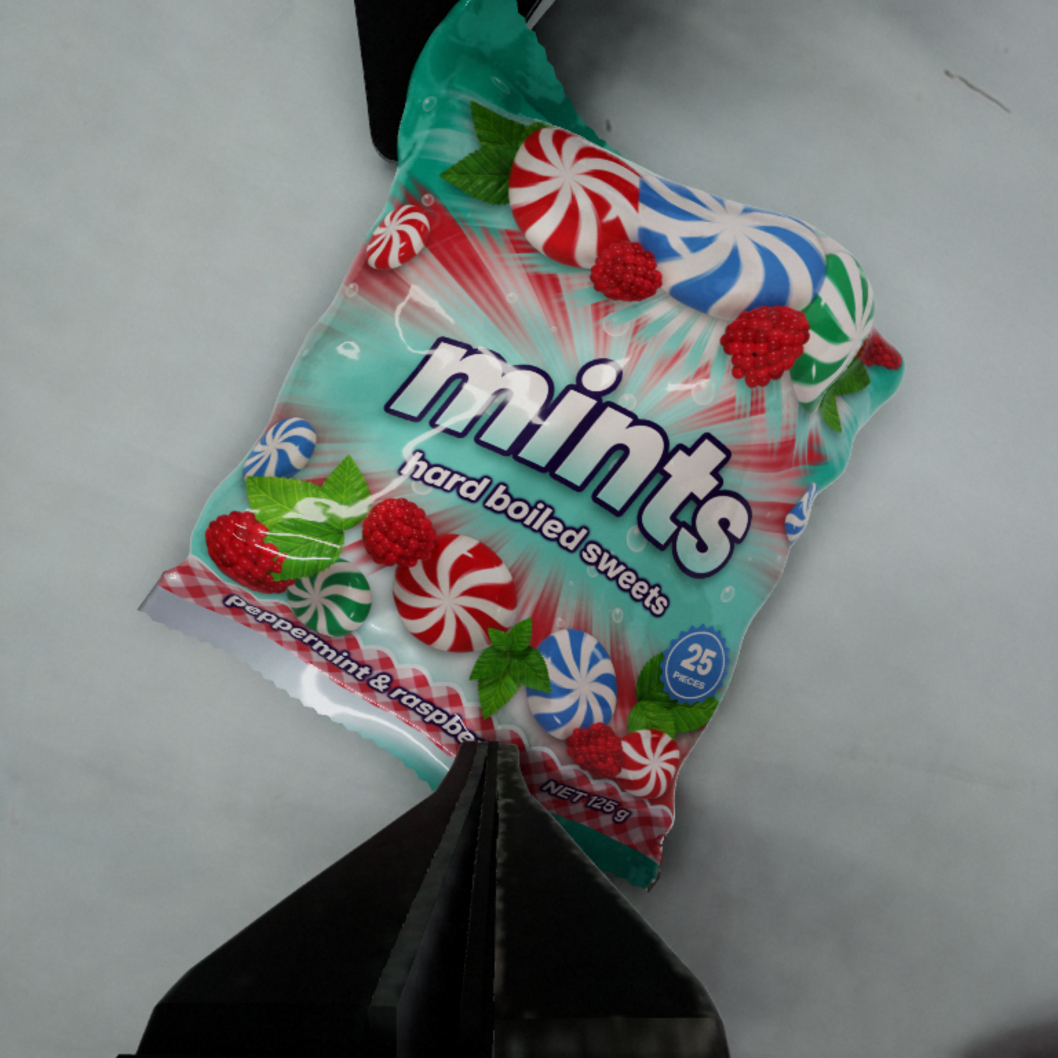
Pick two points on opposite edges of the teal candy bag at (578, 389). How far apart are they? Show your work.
Physical span ≈ 14.0 cm
Opposite edges: (392, 754), (683, 184)
Apparent span = sqrt((683 - 392)^2 + (754 - 184)^2) = 640 px
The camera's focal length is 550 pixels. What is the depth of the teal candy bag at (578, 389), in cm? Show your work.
Depth = focal length * physical span / apparent span = 550 * 14.0 / 640 = 12.0 cm
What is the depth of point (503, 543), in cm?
12.2
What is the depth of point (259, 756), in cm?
12.7
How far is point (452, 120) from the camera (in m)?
0.118
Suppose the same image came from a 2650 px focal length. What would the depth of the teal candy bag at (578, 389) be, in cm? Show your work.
Depth = focal length * physical span / apparent span = 2650 * 14.0 / 640 = 58.0 cm
